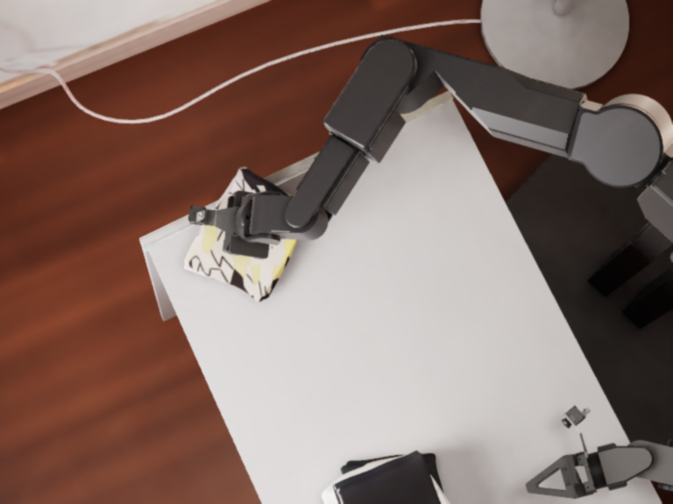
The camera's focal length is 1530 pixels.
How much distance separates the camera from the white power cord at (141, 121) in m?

3.38 m.

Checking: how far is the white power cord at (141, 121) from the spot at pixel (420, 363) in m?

1.10 m.

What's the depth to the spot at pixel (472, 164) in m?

2.65 m.

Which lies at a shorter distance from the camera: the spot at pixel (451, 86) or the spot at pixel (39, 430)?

The spot at pixel (451, 86).

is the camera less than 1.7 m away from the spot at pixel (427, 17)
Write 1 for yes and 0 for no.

0

